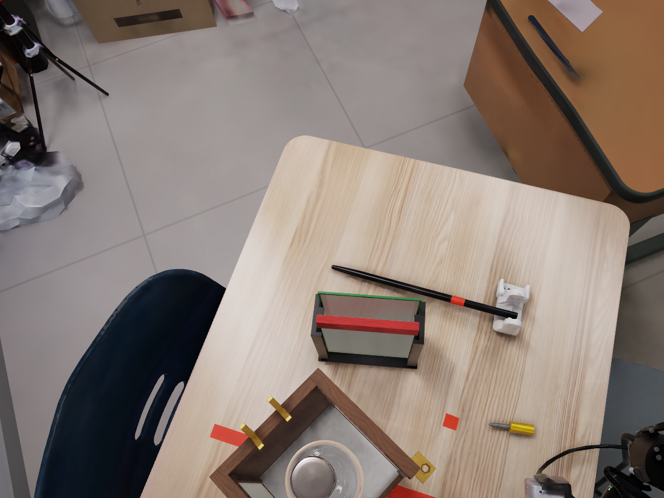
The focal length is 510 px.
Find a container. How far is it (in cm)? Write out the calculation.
Location: (318, 478)
Opposite edges: (290, 480), (336, 480)
Apparent size = 336 − 290 = 46 px
Physical size ≈ 4.7 cm
Distance from the camera = focal length × physical size ÷ apparent size = 510 × 4.7 ÷ 46 = 52.1 cm
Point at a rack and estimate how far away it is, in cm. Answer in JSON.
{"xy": [366, 359], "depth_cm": 77.8}
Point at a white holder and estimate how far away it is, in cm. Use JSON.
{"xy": [507, 294], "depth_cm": 77.9}
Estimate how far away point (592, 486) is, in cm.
70.6
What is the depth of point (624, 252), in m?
0.825
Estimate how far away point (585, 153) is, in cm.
92.5
